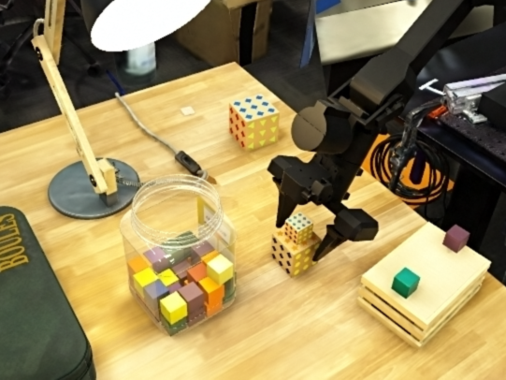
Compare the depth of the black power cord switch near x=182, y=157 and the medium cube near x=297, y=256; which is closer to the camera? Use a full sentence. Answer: Measured from the camera, the closer of the black power cord switch near x=182, y=157 and the medium cube near x=297, y=256 is the medium cube.
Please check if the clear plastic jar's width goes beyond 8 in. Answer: no
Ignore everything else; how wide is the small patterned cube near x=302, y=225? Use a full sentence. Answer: The span of the small patterned cube near x=302, y=225 from edge to edge is 1.7 in.
